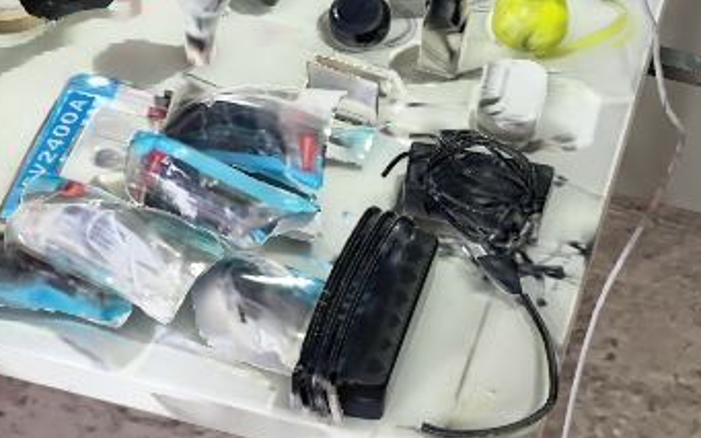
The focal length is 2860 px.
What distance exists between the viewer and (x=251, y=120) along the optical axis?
244.0 cm

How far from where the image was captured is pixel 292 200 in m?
2.394

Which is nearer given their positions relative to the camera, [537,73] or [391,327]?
[391,327]

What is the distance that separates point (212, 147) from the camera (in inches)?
96.14

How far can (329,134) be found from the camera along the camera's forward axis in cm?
251.5

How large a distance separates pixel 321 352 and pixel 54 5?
424mm

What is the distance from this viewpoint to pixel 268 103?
8.034 ft

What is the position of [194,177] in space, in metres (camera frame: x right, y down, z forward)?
(-0.131, -0.035, 2.400)

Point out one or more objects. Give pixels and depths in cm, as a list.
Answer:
- black power strip (383, 311): 234.9 cm
- white charger (514, 112): 251.7 cm
- black power adapter (519, 206): 242.4 cm

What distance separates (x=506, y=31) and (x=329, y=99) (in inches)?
8.56

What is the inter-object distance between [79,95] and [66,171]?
0.115 meters

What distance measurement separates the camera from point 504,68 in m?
2.549

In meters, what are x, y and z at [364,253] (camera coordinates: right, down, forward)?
(0.012, 0.029, 2.373)

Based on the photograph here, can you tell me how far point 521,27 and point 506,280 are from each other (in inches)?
11.12

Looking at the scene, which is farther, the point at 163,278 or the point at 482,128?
the point at 482,128

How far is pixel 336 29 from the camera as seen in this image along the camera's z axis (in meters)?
2.592

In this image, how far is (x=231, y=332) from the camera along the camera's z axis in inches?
93.11
